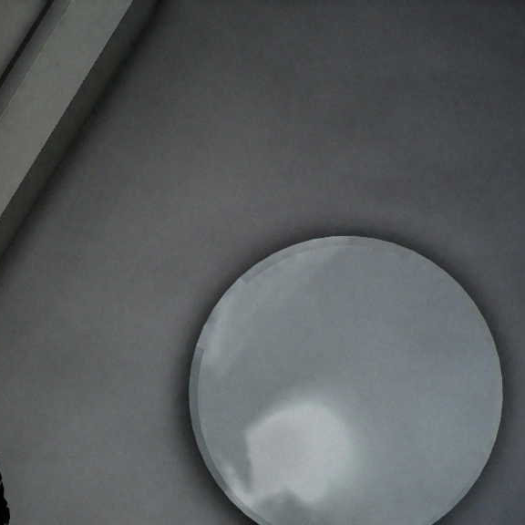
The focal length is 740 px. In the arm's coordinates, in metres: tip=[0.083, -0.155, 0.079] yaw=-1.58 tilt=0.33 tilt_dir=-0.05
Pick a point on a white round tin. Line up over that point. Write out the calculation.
White round tin: pixel (402, 386)
Going straight down, the gripper lands at: (337, 390)
Gap right in the image: about 0.013 m
Gap up in the image: about 0.001 m
Image right, in the arm's axes = (cos(yaw), sin(yaw)) = (cos(-1.58), sin(-1.58)) = (-0.009, -1.000)
Image up, in the arm's axes = (-sin(yaw), cos(yaw)) = (1.000, -0.009)
Move = gap right * image right + gap up * image up = 0.013 * (-0.009, -1.000) + 0.001 * (1.000, -0.009) = (0.001, -0.013) m
Target = tip + move = (0.083, -0.155) + (0.001, -0.013) = (0.084, -0.168) m
Distance to move = sqrt(0.001^2 + (-0.013)^2) = 0.013 m
Already lined up (within 0.02 m)? 0.013 < 0.02, so yes
